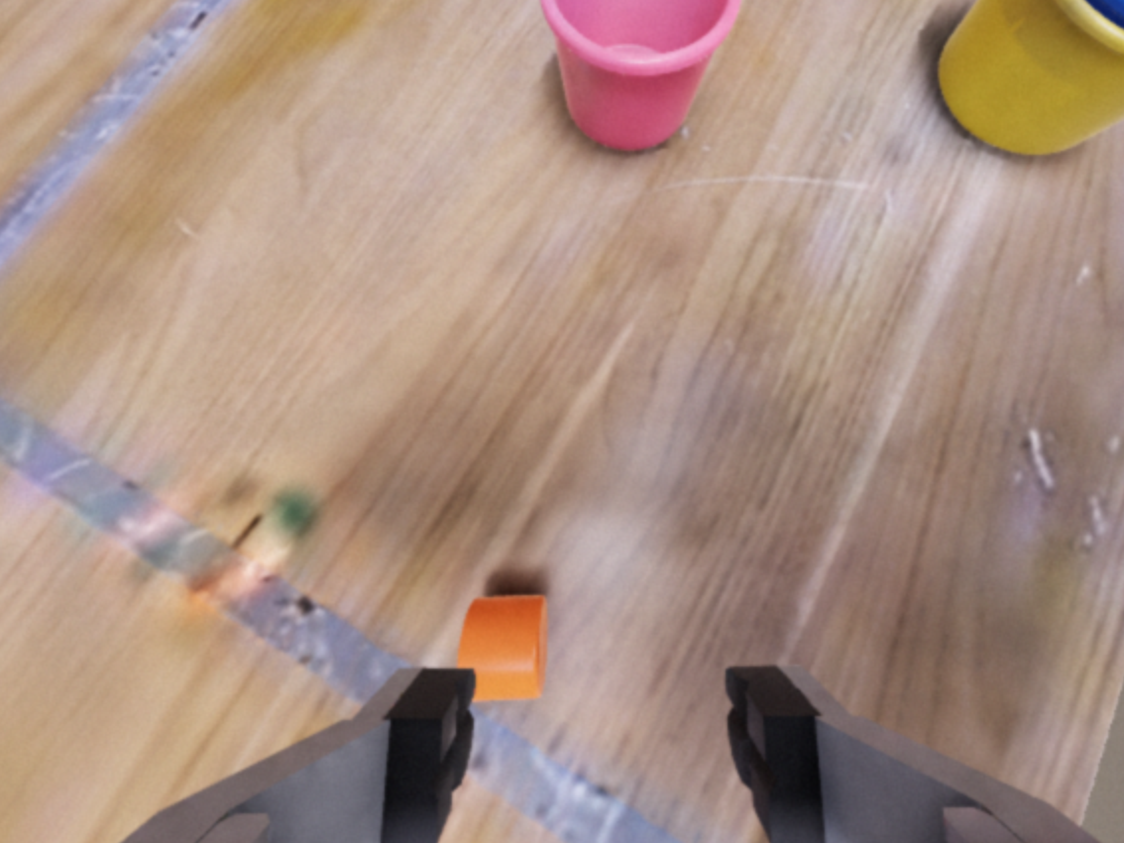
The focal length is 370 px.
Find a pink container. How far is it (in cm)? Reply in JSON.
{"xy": [643, 12], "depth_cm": 15.4}
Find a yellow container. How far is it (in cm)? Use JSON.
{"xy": [1019, 52], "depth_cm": 13.6}
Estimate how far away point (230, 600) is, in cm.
13.2
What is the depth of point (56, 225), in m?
0.153
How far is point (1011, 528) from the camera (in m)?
0.140
